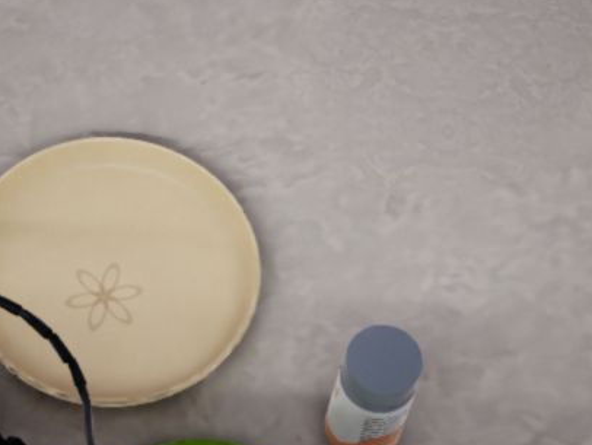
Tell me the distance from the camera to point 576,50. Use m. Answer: 1.66 m
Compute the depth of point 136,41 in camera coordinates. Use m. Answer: 1.62 m
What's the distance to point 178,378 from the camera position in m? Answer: 1.49 m
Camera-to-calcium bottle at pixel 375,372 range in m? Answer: 1.40 m
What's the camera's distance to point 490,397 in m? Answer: 1.51 m
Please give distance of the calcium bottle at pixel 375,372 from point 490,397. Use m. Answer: 0.15 m
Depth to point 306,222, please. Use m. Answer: 1.57 m
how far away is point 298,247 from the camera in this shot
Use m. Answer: 1.56 m
